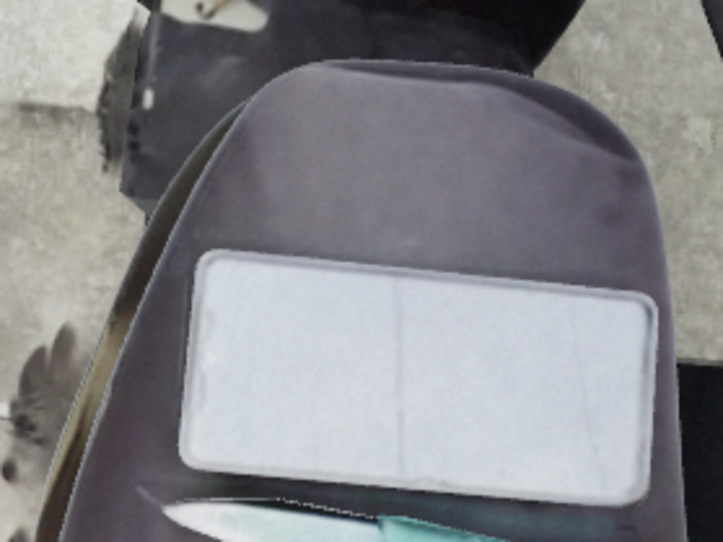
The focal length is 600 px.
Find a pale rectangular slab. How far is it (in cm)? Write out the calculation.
Location: (327, 382)
Edge pixels: (186, 357), (652, 400)
Size in the image = √((652 − 186)² + (400 − 357)²) = 468 px
True size ≈ 16.5 cm
Distance = focal length × true size ÷ size in the image = 600 × 16.5 ÷ 468 = 21.2 cm
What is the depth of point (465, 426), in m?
0.211
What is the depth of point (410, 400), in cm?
21.0
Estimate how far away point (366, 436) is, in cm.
20.9
